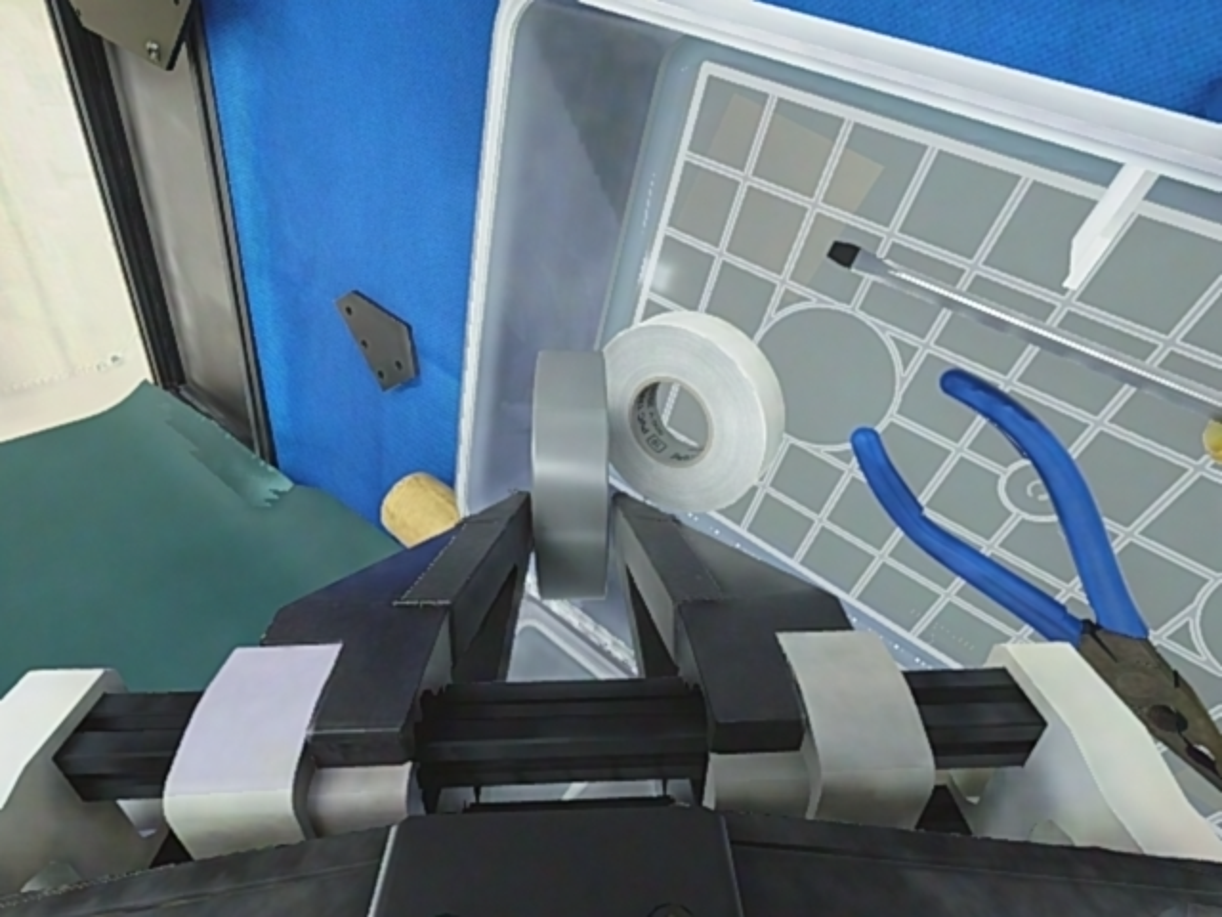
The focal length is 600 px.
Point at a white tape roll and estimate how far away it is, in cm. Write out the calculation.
Location: (678, 465)
Opposite edges: (690, 311), (700, 511)
Size in pixels = √((700 - 690)² + (511 - 311)²) = 200 px
Physical size ≈ 7.3 cm
Depth = focal length × physical size / size in pixels = 600 × 7.3 / 200 = 21.9 cm
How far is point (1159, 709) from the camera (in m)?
0.175
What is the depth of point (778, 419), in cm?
20.5
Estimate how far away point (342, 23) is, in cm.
26.4
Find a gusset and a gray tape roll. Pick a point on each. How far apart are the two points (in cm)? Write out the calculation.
Gusset: at (388, 356), depth ≈ 33.7 cm
Gray tape roll: at (575, 488), depth ≈ 14.8 cm
Gap across the image ≈ 13.2 cm
Depth gap = 33.7 - 14.8 = 18.9 cm
Distance = √(gap across the image² + depth gap²) = √(13.2² + 18.9²) = 23.1 cm
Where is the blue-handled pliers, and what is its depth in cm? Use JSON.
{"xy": [1127, 637], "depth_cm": 16.7}
